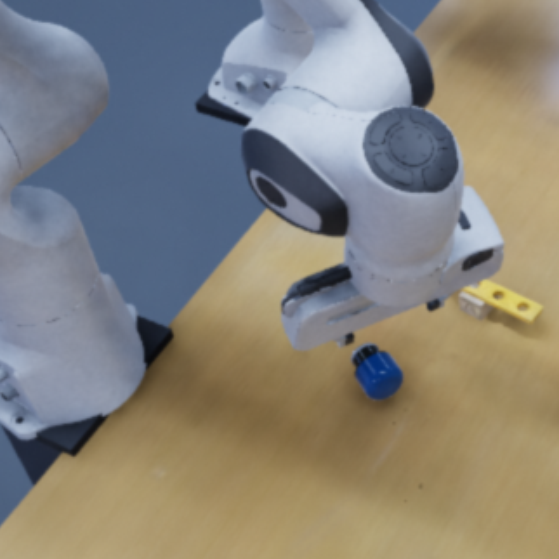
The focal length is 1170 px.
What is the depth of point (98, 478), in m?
1.15
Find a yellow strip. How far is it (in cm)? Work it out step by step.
Position in the image: (537, 309)
Edge pixels: (477, 286), (538, 315)
Size in pixels = sqrt((538 - 477)^2 + (315 - 286)^2) = 68 px
True size ≈ 7.4 cm
Depth = focal length * true size / size in pixels = 1170 * 7.4 / 68 = 127.3 cm
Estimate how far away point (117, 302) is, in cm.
120.6
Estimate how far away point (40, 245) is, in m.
1.04
